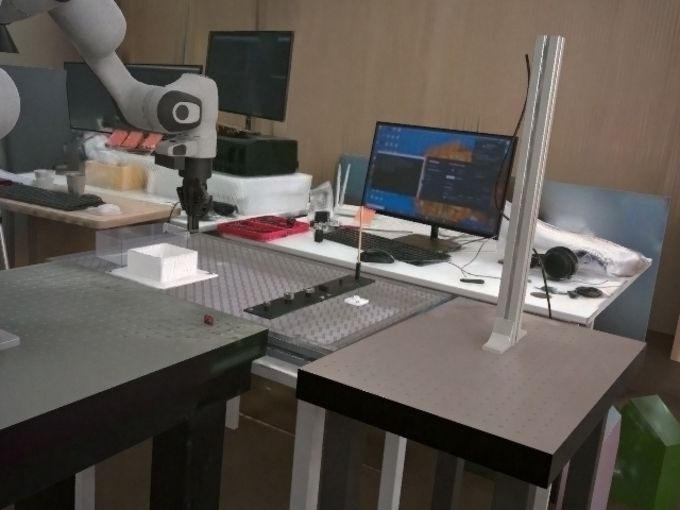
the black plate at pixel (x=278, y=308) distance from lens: 1.39 metres
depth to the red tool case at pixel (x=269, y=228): 2.37 metres
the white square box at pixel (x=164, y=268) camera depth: 1.49 metres
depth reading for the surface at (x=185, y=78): 1.50 metres
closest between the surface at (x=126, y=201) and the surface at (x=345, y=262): the surface at (x=345, y=262)
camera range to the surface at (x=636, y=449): 2.16 metres
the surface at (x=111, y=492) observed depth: 2.05 metres
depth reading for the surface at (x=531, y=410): 1.04 metres
